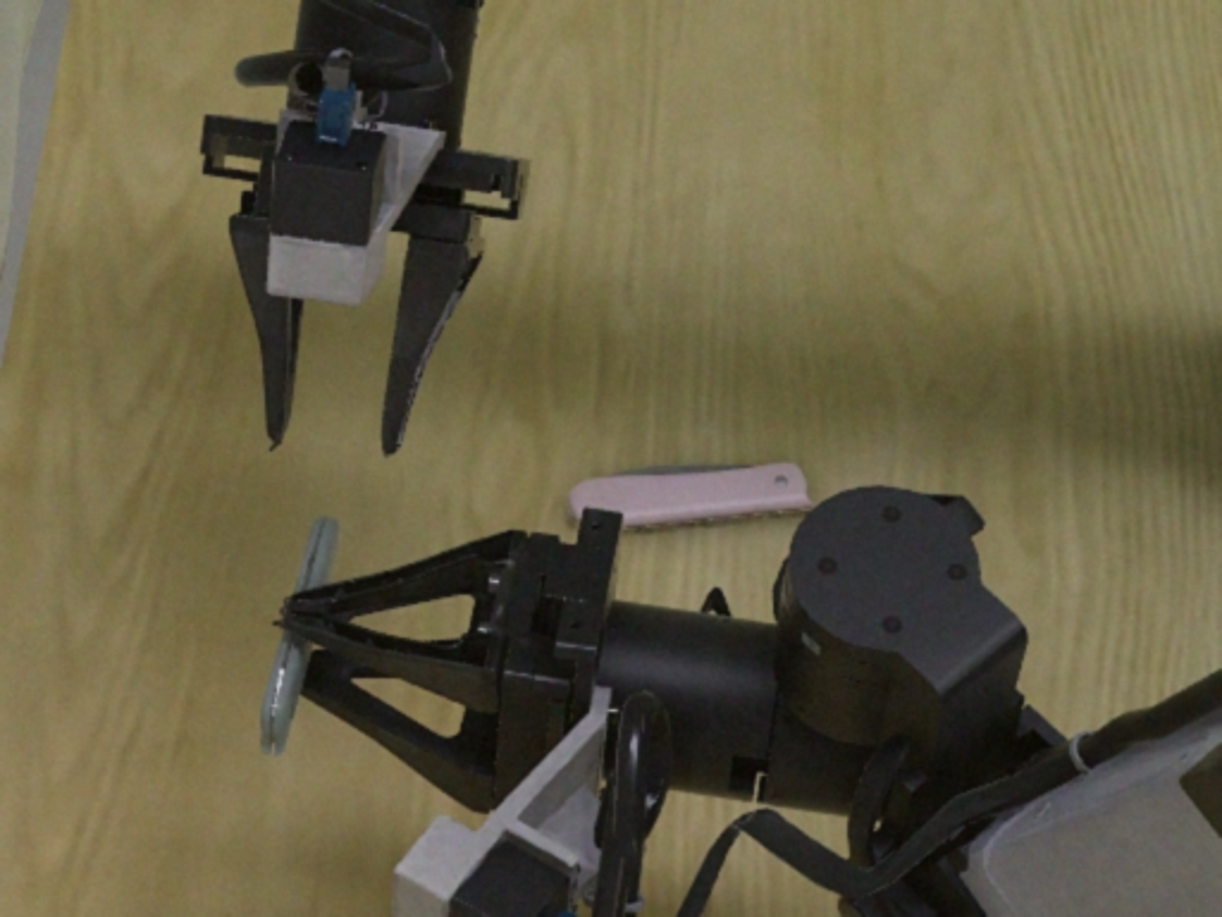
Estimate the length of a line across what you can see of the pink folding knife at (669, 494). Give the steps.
Physical span ≈ 9.2 cm
Opposite edges: (568, 505), (806, 480)
Apparent span = √((806 − 568)² + (505 − 480)²) = 239 px
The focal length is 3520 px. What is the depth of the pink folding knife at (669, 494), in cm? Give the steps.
Distance from the camera = focal length × physical span ÷ apparent span = 3520 × 9.2 ÷ 239 = 135.5 cm
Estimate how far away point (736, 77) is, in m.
1.45
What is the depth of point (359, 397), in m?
1.36
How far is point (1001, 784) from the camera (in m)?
1.02
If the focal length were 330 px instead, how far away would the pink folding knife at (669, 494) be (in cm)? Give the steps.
Distance from the camera = focal length × physical span ÷ apparent span = 330 × 9.2 ÷ 239 = 12.7 cm
